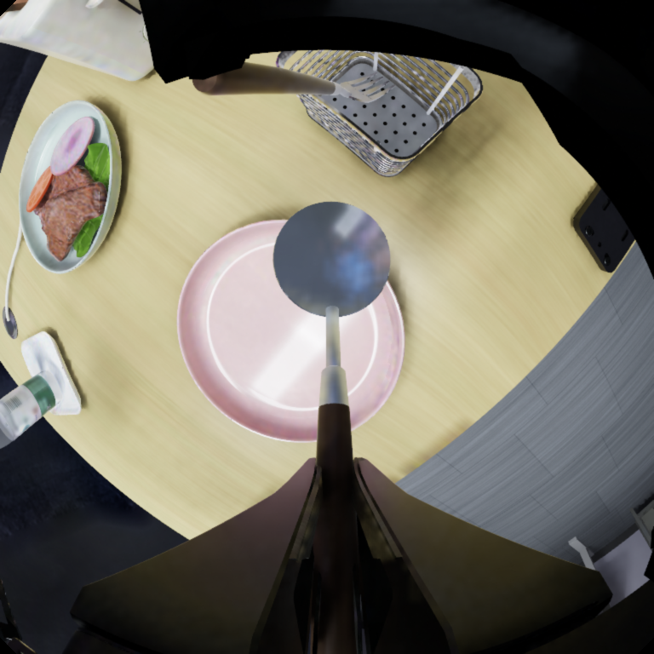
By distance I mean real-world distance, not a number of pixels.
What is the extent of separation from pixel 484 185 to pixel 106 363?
0.477 m

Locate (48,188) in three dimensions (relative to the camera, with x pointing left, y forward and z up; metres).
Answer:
(0.343, 0.246, 0.171)

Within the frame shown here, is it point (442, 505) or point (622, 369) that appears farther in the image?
point (442, 505)

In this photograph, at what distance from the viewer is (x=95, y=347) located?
0.335 meters

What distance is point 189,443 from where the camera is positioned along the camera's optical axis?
36.3cm

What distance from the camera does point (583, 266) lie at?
0.230 m

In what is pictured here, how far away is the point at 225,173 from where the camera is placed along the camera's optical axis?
0.247 m

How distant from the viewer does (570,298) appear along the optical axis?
242 mm

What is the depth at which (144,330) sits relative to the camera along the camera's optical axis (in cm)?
31.4

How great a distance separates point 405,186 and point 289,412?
0.245 metres

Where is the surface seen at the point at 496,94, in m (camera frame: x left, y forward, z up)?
(-0.150, 0.192, 0.205)

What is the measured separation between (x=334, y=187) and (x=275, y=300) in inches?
4.41

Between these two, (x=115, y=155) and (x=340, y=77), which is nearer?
(x=340, y=77)

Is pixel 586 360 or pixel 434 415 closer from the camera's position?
pixel 434 415

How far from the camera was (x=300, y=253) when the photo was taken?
0.127 meters

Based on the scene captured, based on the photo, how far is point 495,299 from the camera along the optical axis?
0.838ft

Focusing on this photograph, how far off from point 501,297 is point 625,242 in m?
0.156

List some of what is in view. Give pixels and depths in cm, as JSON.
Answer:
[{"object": "spoon", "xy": [331, 274], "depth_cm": 12.7}, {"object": "onion slice", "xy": [66, 154], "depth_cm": 23.1}, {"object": "silver wire cutlery holder", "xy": [376, 129], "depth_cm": 21.3}, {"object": "fork", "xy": [259, 79], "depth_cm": 8.2}, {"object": "white square dish", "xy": [37, 345], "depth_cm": 35.4}, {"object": "clear water bottle", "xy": [45, 397], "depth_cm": 33.7}]
